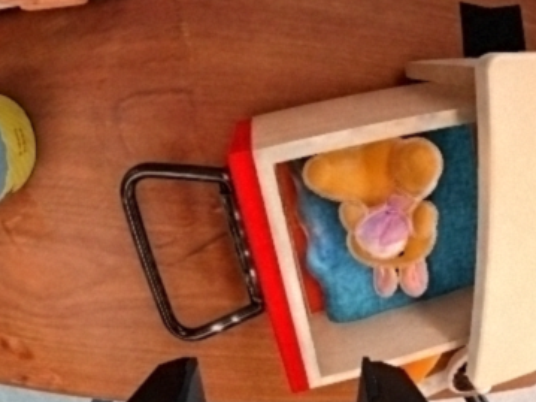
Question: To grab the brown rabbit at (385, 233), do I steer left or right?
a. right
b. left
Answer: a

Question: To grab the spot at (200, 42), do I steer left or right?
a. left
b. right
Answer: a

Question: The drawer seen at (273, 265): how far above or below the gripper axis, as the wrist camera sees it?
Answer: up: 1.0 cm

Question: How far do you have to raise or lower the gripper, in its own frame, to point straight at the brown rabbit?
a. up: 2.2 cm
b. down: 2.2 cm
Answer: a

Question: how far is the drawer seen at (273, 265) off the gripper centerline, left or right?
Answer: left: 0.4 cm

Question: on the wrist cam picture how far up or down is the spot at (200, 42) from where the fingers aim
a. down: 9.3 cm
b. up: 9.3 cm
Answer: b

